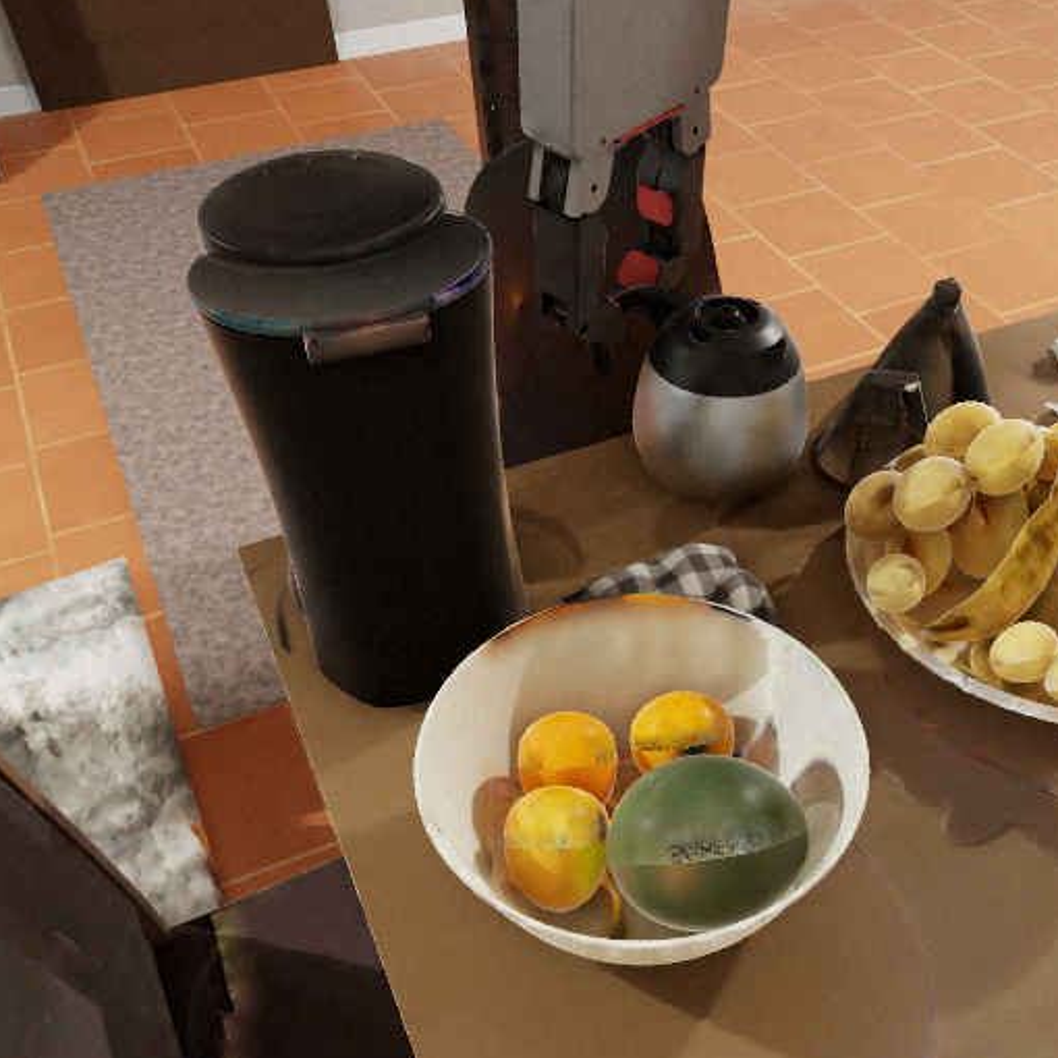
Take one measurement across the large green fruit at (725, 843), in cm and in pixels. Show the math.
Physical size ≈ 10.7 cm
Edges: (608, 843), (808, 843)
Size in the image = 808 - 608 = 200 px
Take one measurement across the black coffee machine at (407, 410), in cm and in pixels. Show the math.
Physical size ≈ 14.2 cm
Edges: (259, 461), (495, 380)
Size in the image = √((495 - 259)² + (461 - 380)²) = 250 px
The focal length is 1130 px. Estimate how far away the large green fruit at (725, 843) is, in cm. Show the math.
Depth = focal length × physical size / size in the image = 1130 × 10.7 / 200 = 60.5 cm
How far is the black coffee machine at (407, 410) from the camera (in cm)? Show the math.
Depth = focal length × physical size / size in the image = 1130 × 14.2 / 250 = 64.2 cm
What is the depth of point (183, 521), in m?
2.02
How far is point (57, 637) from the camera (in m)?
1.80
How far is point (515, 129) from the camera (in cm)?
146.1
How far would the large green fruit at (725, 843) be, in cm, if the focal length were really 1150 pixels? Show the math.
Depth = focal length × physical size / size in the image = 1150 × 10.7 / 200 = 61.5 cm
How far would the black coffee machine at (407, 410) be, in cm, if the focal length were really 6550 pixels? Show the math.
Depth = focal length × physical size / size in the image = 6550 × 14.2 / 250 = 372.0 cm
